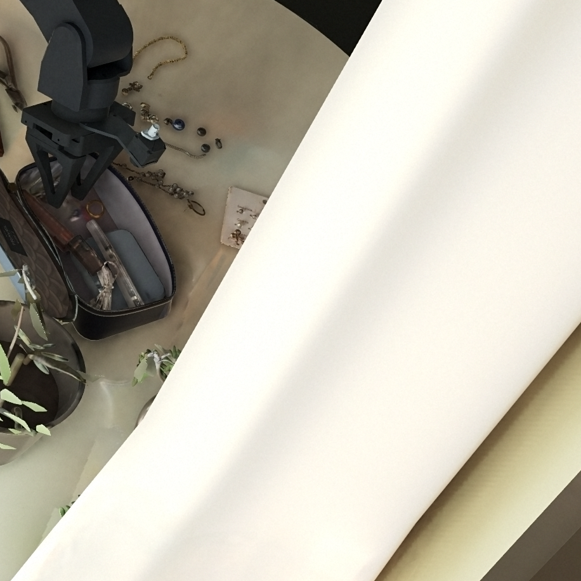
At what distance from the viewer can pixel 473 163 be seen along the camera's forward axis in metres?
1.39

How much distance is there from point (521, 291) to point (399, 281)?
82mm

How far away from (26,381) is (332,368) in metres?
0.58

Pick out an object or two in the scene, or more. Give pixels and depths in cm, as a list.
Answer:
- clear makeup tube [123,279]: 224.2 cm

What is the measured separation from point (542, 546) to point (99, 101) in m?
0.61

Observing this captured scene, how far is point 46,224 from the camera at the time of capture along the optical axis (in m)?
2.25

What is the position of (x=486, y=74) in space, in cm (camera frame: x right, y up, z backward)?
(11.4, 12.6, -129.8)

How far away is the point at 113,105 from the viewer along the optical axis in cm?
222.0

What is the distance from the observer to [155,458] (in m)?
1.70

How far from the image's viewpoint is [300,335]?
1.52m

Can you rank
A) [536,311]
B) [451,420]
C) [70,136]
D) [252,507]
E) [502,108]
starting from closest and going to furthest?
[502,108], [536,311], [451,420], [252,507], [70,136]

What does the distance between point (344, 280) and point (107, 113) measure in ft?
2.53

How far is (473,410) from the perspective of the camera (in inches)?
62.59

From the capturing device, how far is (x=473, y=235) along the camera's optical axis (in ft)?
4.77

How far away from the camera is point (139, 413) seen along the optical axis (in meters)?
2.14

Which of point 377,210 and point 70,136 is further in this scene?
point 70,136

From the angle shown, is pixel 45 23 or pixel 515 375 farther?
pixel 45 23

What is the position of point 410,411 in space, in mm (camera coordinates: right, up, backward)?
(87, -88, -1612)
